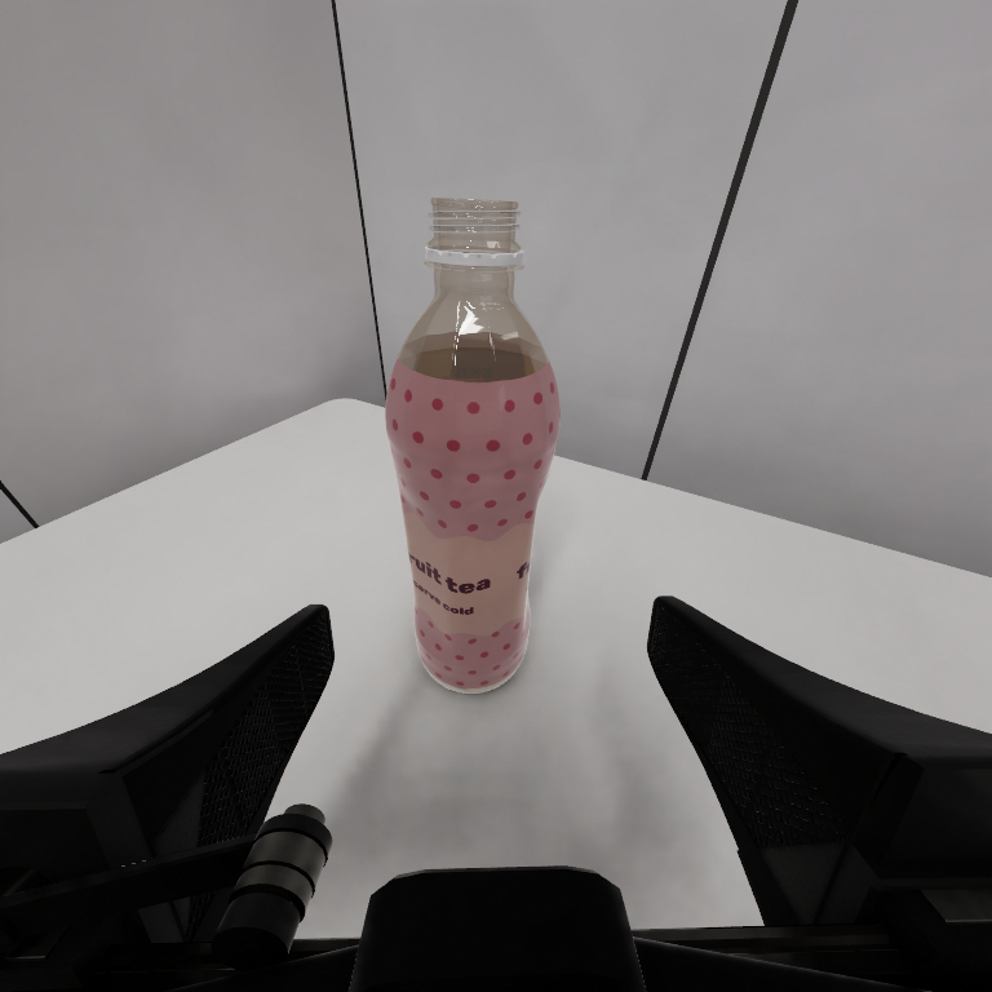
Does the pink tea bottle at (499, 394) measure less than 0.03 m from side to side? Answer in JSON.
Answer:
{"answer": false}
